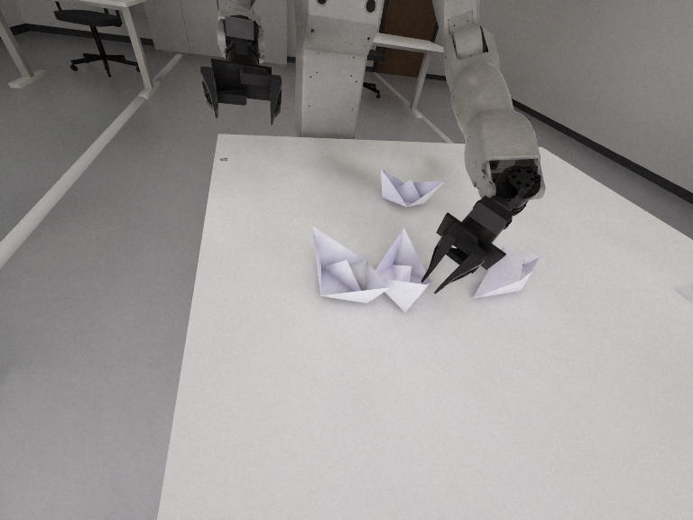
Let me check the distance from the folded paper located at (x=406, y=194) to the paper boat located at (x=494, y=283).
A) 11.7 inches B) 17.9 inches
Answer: A)
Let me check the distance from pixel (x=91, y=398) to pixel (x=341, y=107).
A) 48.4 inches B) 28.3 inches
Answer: A)
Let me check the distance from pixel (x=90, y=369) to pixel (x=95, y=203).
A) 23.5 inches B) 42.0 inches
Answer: B)
